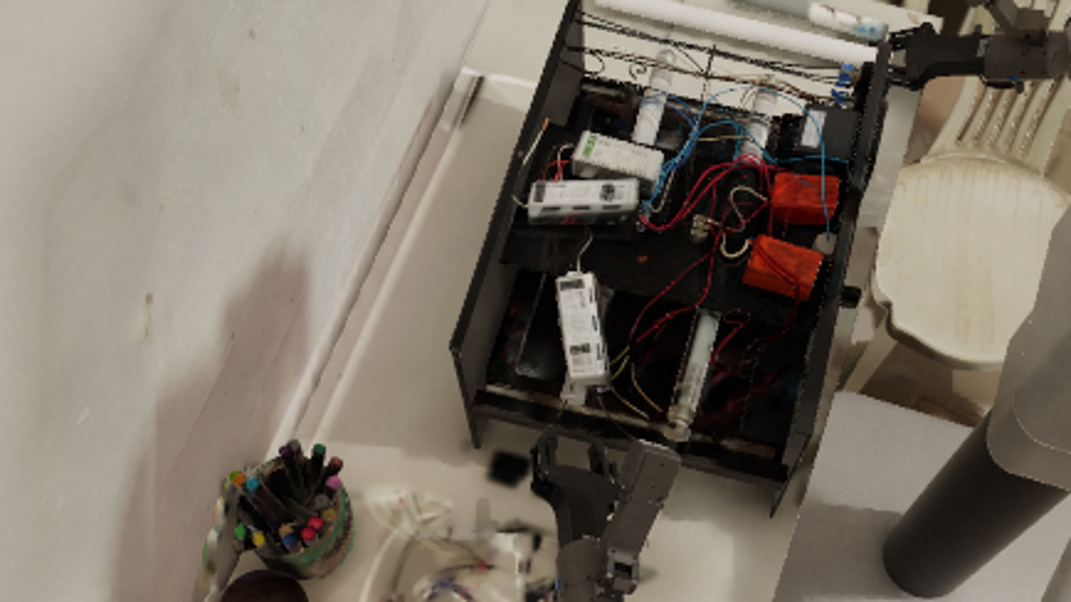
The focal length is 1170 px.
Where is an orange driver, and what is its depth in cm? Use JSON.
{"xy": [798, 267], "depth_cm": 114.0}
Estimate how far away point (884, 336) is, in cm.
188.7
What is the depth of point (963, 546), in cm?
152.0
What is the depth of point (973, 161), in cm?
187.6
